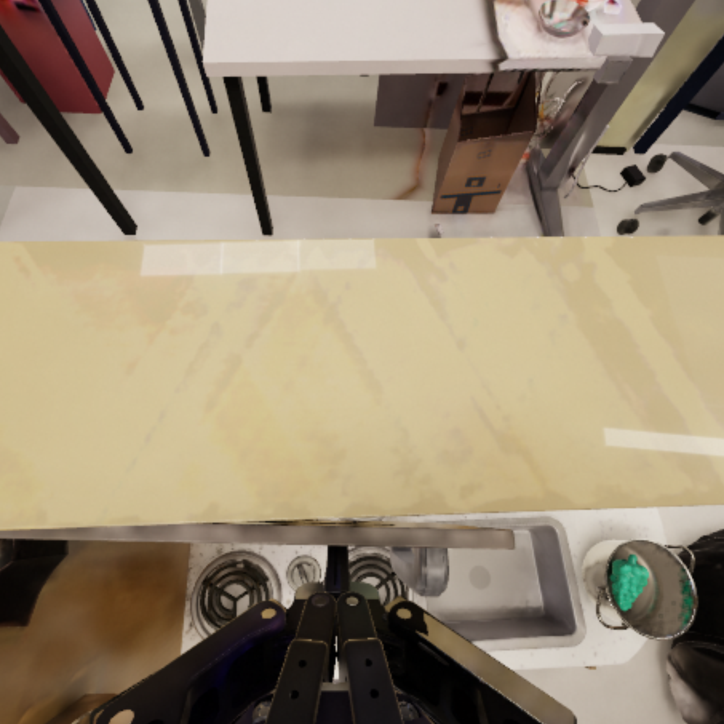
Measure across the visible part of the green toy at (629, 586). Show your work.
Actual span ~ 7.8 cm
Opposite edges: (629, 554), (629, 608)
Apparent span = 608 - 554 = 54 px
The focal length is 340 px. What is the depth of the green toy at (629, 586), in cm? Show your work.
Depth = focal length * actual span / apparent span = 340 * 7.8 / 54 = 49.1 cm
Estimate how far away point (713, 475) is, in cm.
16.0
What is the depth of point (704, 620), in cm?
93.3
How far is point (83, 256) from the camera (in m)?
0.19
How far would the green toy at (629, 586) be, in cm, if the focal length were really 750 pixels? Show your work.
Depth = focal length * actual span / apparent span = 750 * 7.8 / 54 = 108.3 cm
